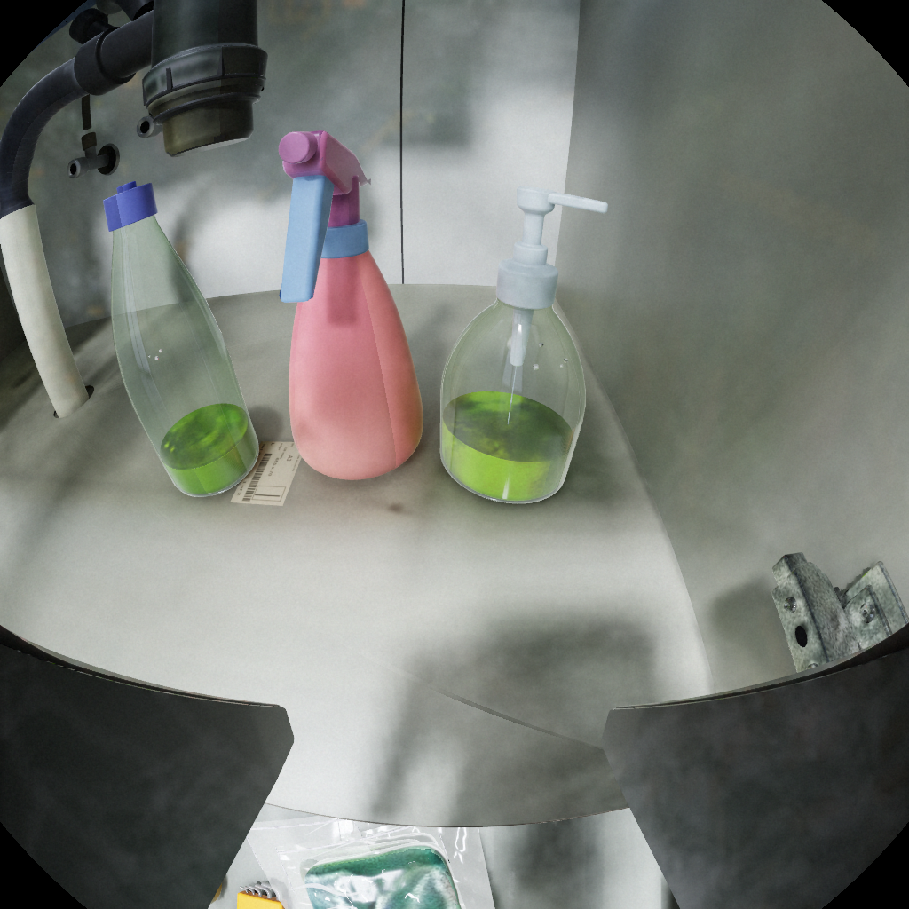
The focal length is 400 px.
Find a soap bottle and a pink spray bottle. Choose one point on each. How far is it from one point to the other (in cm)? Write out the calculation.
Soap bottle: pixel (533, 399), depth ≈ 19.0 cm
Pink spray bottle: pixel (329, 274), depth ≈ 17.7 cm
Gap in the image plane ≈ 11.6 cm
Depth gap = 19.0 - 17.7 = 1.3 cm
Straight-line distance = √(gap in the image plane² + depth gap²) = √(11.6² + 1.3²) = 11.7 cm
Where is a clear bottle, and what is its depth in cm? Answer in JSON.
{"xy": [203, 423], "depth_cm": 20.0}
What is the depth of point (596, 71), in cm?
26.0
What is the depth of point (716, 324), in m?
0.174
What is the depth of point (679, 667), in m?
0.164
